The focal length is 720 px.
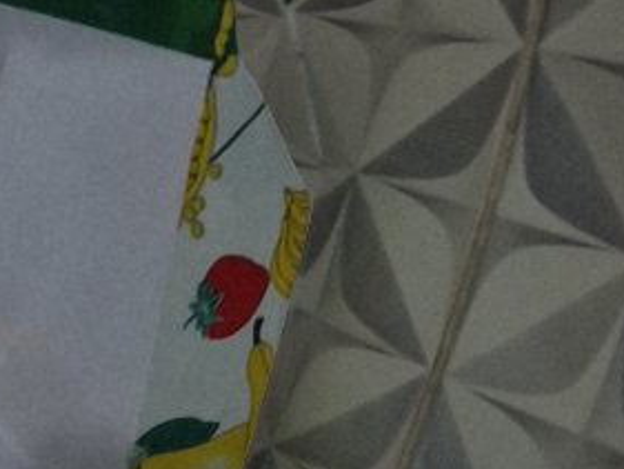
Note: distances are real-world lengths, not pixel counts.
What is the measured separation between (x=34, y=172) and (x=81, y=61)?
5.0cm

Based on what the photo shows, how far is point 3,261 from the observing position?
0.276 m

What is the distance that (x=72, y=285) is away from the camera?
0.307 metres

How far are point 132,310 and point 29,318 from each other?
0.056m

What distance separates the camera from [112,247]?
0.318m

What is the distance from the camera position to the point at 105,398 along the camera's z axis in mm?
341

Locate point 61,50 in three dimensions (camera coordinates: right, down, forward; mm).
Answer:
(-100, -73, 268)

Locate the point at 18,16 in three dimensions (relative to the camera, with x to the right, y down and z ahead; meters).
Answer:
(-0.111, -0.082, 0.249)

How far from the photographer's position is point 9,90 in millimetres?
256

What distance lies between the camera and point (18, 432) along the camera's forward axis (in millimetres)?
307

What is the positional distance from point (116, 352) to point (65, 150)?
0.107 m

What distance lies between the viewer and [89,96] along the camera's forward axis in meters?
0.285

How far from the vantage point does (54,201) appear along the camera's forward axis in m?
0.287

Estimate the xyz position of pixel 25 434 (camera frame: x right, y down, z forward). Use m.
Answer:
(-0.130, 0.096, 0.310)

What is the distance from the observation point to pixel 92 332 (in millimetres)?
323
